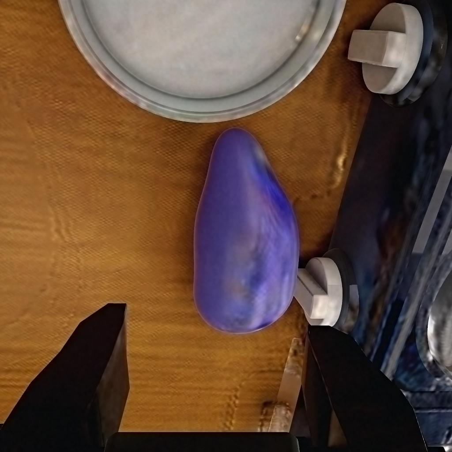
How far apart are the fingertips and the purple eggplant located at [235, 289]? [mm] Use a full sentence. Distance from the claw tips to the purple eggplant is estimated at 32 millimeters.
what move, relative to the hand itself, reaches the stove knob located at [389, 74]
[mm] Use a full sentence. My fingers reach the stove knob located at [389, 74] once I move 54 millimeters right, 67 millimeters up and 52 millimeters forward.
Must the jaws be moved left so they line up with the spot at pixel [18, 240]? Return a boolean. true
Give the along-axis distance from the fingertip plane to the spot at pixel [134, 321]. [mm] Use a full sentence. The along-axis distance from the fingertips to the spot at pixel [134, 321] works out to 63 millimeters.
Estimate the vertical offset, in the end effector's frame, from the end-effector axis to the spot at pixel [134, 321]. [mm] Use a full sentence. In the gripper frame, the vertical correction needed to align with the spot at pixel [134, 321] is 37 millimeters down.
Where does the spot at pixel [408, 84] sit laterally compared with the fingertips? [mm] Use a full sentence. For the fingers to line up with the spot at pixel [408, 84], the hand should shift 60 millimeters right.
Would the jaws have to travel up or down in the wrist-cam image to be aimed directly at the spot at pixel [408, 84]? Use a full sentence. From the wrist cam's viewpoint, getting the tool on the spot at pixel [408, 84] means going up.
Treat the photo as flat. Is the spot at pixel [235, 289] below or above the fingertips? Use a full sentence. In the photo, the spot at pixel [235, 289] is above the fingertips.
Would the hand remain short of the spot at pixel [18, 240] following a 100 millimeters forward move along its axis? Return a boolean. false
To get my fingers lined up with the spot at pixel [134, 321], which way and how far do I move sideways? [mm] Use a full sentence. The left-right offset of the spot at pixel [134, 321] with respect to the end effector is 36 millimeters left.
